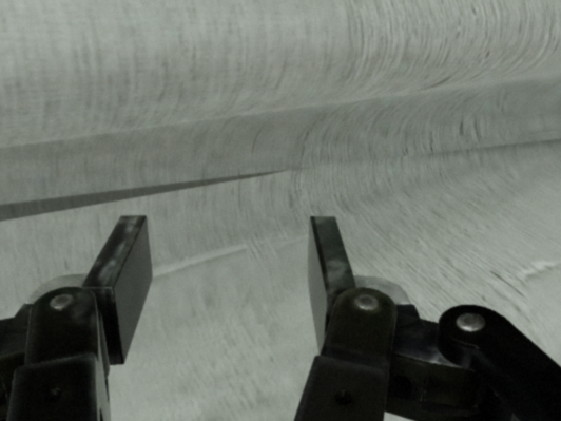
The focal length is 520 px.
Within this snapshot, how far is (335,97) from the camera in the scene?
23.5 cm

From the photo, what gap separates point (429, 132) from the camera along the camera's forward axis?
1.288 ft

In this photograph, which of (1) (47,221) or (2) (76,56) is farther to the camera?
(1) (47,221)

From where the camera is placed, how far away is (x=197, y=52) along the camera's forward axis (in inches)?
6.78

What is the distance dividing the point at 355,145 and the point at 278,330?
148 millimetres

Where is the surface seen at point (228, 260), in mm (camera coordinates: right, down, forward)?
(-31, 30, 308)

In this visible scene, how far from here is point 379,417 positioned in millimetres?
72

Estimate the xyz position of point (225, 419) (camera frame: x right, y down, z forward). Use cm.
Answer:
(-2.5, 9.2, 22.7)

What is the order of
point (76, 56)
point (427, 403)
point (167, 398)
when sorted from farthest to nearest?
point (167, 398) → point (76, 56) → point (427, 403)

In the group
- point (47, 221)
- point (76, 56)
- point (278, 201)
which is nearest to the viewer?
point (76, 56)

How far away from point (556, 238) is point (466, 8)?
0.642ft

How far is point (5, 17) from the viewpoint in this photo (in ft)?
0.461

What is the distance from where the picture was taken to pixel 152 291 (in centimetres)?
28.2

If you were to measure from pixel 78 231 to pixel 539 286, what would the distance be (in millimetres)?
272

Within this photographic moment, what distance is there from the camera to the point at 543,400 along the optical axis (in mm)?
80

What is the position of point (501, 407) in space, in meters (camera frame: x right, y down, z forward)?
(0.040, 0.035, 0.094)

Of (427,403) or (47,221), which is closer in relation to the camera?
(427,403)

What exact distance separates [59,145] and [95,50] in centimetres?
10.2

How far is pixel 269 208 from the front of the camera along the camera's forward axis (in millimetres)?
333

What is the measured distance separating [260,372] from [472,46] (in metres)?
0.186

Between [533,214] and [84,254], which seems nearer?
[84,254]

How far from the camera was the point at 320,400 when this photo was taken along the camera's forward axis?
0.074 m

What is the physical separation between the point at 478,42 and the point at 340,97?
0.245 feet
